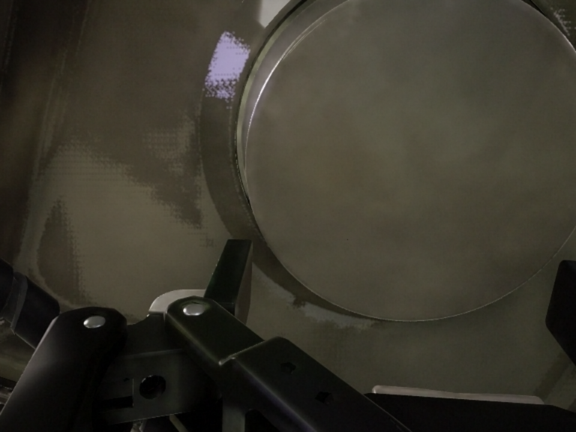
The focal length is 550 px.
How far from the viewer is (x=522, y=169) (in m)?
0.132

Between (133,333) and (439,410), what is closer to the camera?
(439,410)

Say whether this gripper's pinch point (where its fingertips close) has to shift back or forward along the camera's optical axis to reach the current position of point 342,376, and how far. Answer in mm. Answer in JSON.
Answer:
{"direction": "forward", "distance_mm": 26}

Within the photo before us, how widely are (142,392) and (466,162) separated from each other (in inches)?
3.53

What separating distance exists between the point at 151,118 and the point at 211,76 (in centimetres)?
2.3

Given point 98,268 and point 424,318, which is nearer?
point 424,318

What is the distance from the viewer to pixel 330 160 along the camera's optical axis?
133 millimetres

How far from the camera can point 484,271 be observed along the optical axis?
0.143m

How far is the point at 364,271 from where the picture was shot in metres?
0.144

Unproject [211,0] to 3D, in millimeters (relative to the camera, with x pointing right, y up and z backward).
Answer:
(-21, 60, -152)

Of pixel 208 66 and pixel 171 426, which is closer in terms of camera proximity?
pixel 171 426

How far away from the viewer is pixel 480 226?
138 millimetres

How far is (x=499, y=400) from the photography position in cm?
9.5

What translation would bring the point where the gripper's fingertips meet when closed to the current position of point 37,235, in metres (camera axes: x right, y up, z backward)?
(-0.115, 0.008, -0.010)

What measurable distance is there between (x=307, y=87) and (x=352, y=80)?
0.034 ft

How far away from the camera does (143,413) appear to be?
111 mm

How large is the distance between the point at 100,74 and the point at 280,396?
11.7 centimetres

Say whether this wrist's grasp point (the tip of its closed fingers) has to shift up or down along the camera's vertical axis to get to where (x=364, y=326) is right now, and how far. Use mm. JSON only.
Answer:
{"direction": "down", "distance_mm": 23}

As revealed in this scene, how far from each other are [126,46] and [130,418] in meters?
0.102

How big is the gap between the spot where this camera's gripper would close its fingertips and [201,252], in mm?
62

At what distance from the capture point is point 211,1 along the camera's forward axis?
0.152 meters

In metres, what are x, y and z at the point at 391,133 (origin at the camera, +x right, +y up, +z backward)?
(0.024, 0.020, -0.130)

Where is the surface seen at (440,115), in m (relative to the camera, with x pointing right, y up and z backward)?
(0.036, 0.024, -0.128)

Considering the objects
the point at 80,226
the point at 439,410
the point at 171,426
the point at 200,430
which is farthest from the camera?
the point at 80,226

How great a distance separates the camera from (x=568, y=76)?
126 mm

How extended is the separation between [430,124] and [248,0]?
0.201ft

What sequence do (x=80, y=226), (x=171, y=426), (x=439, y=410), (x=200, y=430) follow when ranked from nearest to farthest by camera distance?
(x=439, y=410) → (x=200, y=430) → (x=171, y=426) → (x=80, y=226)
